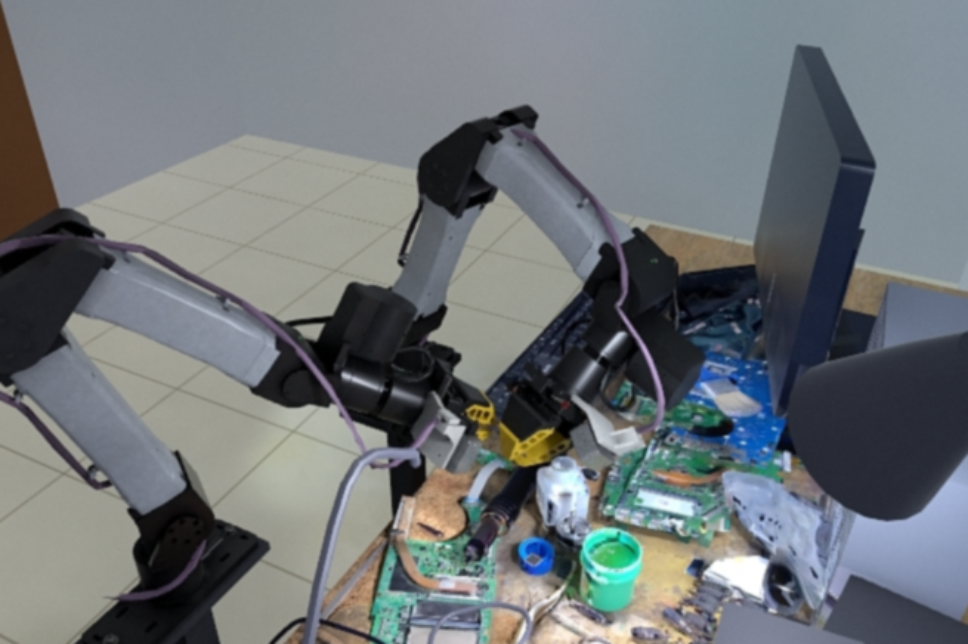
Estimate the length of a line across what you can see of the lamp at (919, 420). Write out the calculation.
True size ~ 8.5 cm
Endpoints: (895, 344), (941, 487)
Size in the image = sqrt((941 - 895)**2 + (487 - 344)**2) = 150 px
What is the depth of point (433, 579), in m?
0.946
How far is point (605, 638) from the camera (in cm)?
87.8
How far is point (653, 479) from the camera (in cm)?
104.1
